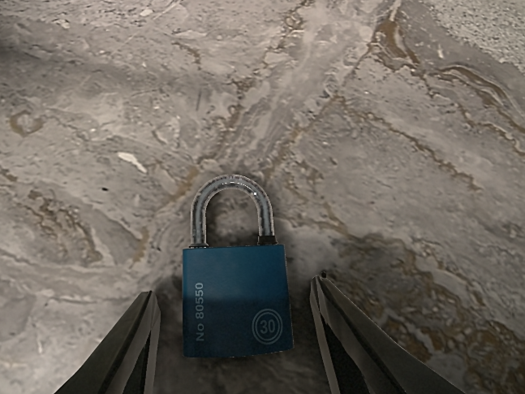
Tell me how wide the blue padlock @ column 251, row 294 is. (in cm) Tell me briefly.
The blue padlock @ column 251, row 294 has a width of 3.6 cm.

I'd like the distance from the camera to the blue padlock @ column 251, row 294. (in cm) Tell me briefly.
The camera is separated from the blue padlock @ column 251, row 294 by 8.9 cm.

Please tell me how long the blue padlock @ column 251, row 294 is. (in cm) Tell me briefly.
The physical length of the blue padlock @ column 251, row 294 comes to roughly 6.1 cm.

